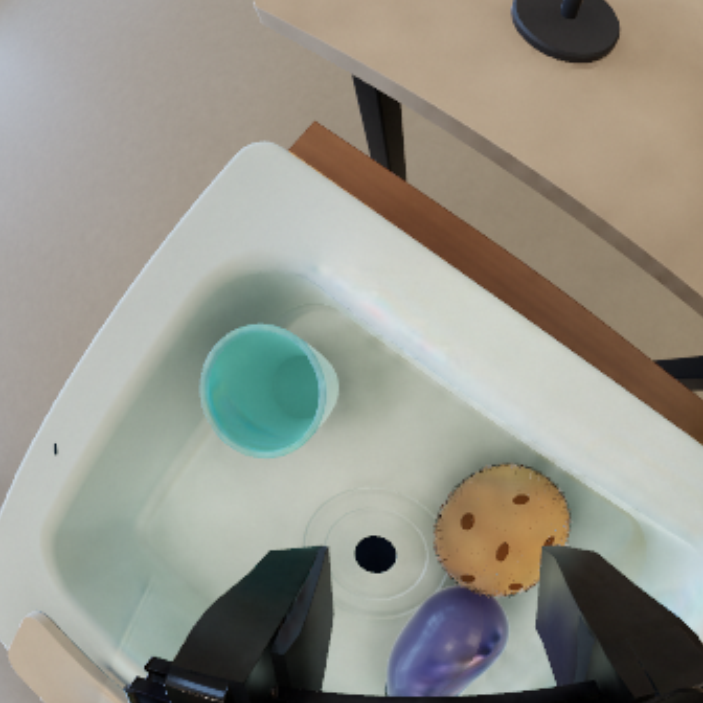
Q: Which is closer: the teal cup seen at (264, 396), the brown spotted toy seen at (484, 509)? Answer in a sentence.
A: The brown spotted toy is nearer the lens.
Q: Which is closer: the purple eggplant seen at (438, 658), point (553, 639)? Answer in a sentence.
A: Point (553, 639) is nearer the lens.
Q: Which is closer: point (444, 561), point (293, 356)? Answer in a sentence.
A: Point (444, 561) is nearer the lens.
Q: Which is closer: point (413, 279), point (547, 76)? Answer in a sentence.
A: Point (413, 279) is nearer the lens.
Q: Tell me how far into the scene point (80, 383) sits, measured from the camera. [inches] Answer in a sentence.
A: The camera is 5.9 inches from point (80, 383).
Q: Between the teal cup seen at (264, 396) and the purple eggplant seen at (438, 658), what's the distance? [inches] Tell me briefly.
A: Roughly 4.8 inches in a straight line.
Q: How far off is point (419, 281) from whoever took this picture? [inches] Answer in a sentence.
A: It's 5.3 inches away.
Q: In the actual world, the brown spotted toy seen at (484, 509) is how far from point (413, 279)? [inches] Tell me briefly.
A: Just about 3.5 inches.
